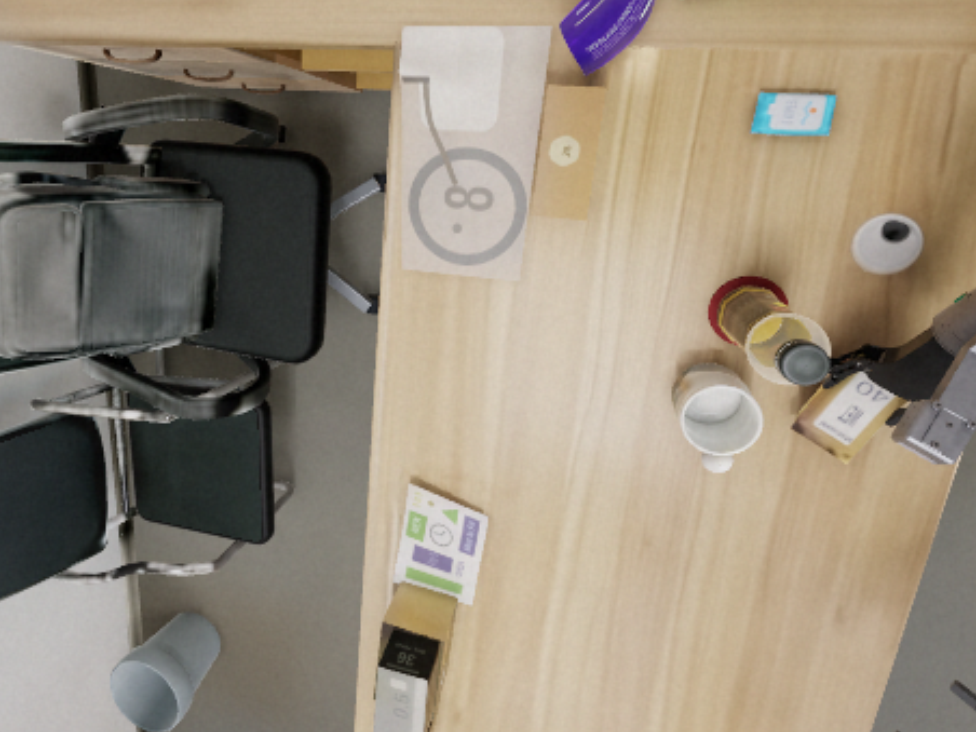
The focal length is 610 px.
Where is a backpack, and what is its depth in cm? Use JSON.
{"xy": [74, 277], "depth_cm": 109.7}
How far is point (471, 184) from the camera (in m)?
0.838
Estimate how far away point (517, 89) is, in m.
0.795
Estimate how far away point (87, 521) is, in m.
1.533
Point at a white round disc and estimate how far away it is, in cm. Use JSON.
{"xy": [890, 232], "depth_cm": 71.3}
